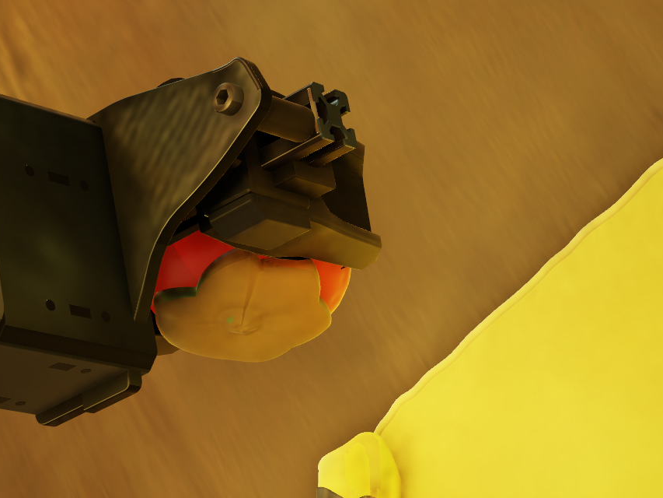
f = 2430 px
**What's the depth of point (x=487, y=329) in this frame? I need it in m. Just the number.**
0.519

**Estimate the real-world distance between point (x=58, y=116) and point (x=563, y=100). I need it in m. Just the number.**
0.140

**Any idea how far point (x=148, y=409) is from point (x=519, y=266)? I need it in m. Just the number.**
0.112

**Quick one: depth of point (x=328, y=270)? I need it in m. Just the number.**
0.457

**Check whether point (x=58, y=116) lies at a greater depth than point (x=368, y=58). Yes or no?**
No.

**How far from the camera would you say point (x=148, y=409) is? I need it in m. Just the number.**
0.585

